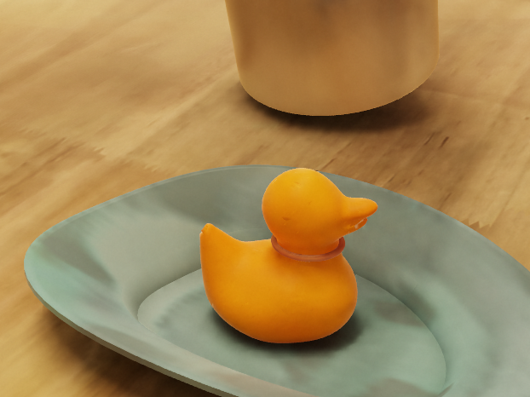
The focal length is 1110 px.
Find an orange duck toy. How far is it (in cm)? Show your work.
Pixel: (267, 284)
Endpoints: (262, 340), (300, 168)
Apparent size = sqrt((300 - 262)**2 + (340 - 168)**2) = 176 px
Real size ~ 5.3 cm
Distance from the camera = focal length * real size / apparent size = 1110 * 5.3 / 176 = 33.4 cm
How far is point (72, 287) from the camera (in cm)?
33.4
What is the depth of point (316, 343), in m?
0.336
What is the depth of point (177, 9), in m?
0.602
